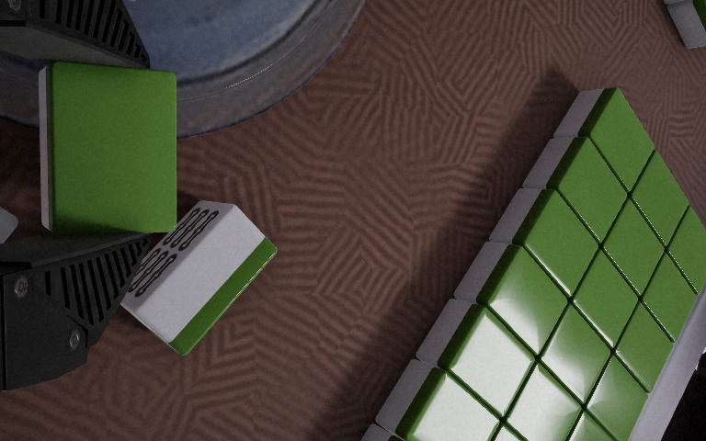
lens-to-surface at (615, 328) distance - 0.362 metres.
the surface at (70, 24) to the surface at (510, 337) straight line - 0.243 metres.
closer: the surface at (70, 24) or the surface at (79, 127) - The surface at (70, 24).
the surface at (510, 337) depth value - 0.316 metres.
